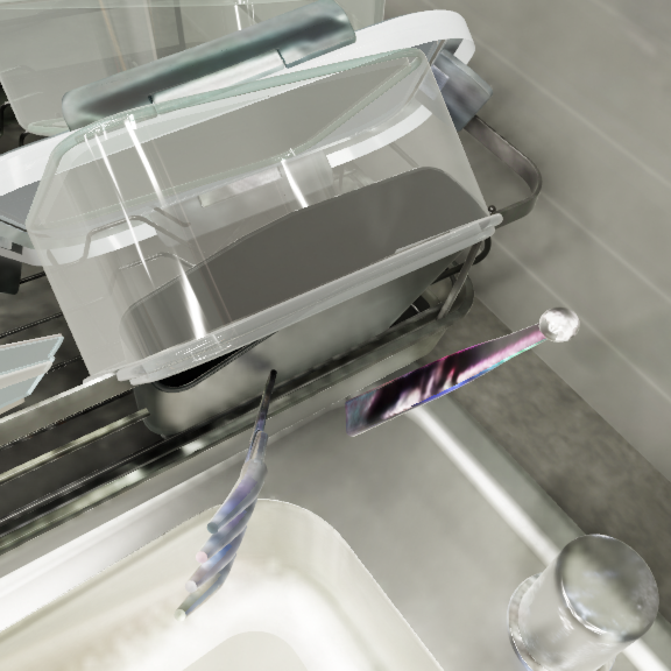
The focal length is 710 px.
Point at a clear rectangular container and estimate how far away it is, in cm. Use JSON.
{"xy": [263, 185], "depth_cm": 20.7}
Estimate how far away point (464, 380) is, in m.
0.221
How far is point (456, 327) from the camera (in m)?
0.426
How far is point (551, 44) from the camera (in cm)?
32.4
